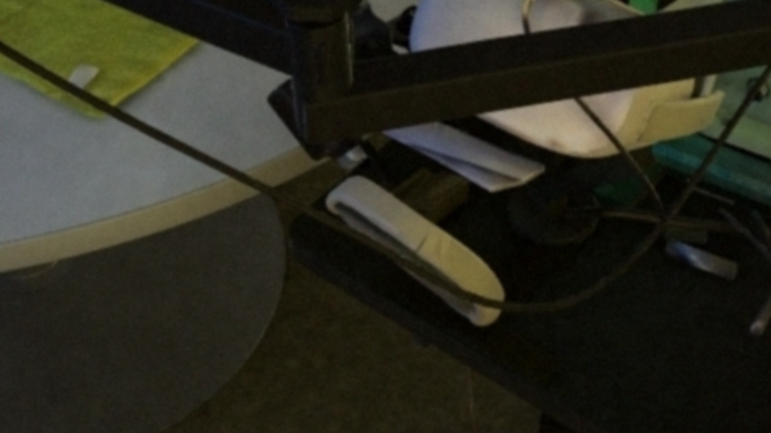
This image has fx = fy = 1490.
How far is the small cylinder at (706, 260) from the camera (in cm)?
99.3
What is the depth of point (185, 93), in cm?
124.6
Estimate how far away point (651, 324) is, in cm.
99.9
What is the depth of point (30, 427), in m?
1.855
